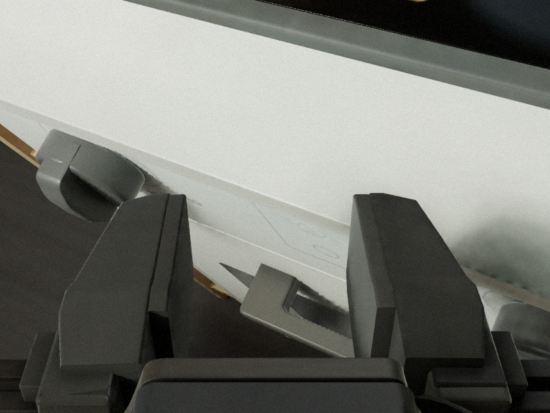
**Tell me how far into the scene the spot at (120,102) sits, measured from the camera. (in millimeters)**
About 207 mm.

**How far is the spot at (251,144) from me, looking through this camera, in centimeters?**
About 19.0 cm.

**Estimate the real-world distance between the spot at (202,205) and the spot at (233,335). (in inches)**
About 19.3 in.

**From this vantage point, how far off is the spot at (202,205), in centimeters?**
About 29.0 cm.

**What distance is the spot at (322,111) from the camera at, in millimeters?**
About 188 mm.

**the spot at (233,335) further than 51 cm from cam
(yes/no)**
Yes.

